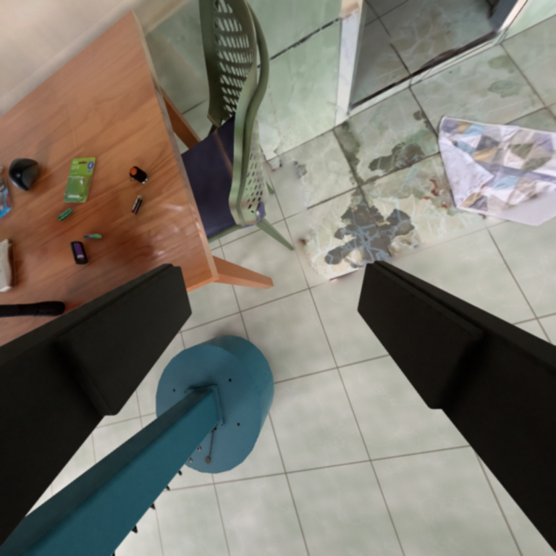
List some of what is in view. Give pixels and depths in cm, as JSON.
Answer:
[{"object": "green empty battery blister pack", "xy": [79, 179], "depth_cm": 44.4}, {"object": "black computer mouse", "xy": [18, 172], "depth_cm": 48.1}, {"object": "patchwork floor rug", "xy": [527, 190], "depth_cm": 84.4}, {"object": "green chair", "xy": [241, 169], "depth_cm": 39.5}]

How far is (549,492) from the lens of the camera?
25mm

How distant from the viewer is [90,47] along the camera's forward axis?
1.680 feet

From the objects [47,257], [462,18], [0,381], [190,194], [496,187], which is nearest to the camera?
[0,381]

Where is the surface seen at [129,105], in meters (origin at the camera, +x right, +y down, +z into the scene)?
(-0.378, -0.438, 0.450)

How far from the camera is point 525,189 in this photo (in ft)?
2.773

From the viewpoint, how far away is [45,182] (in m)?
0.494

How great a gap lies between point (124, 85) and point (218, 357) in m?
0.964

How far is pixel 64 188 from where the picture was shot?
1.556ft

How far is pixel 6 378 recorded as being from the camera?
0.086ft

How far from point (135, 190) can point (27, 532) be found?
2.297 ft

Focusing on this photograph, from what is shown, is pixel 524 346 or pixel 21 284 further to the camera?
pixel 21 284

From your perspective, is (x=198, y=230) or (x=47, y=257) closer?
(x=198, y=230)

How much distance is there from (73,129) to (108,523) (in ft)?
3.189

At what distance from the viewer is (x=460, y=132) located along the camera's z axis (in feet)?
3.044

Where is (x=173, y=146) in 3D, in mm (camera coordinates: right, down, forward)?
(-240, -301, 406)

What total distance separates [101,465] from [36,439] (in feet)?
2.537

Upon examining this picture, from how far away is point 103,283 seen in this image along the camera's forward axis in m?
0.409
